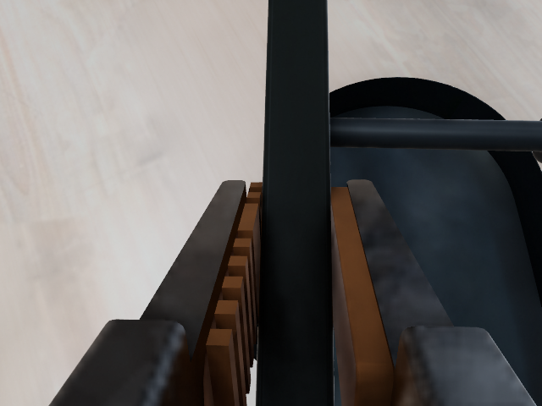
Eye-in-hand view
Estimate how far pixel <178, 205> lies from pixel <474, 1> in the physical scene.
Approx. 28.0cm.

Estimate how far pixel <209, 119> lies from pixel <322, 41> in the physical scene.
Approx. 24.3cm.

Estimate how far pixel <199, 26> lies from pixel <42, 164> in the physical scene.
Approx. 16.2cm.

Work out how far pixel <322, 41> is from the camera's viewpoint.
Approx. 7.1cm.

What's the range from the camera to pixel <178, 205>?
Approx. 28.4cm.

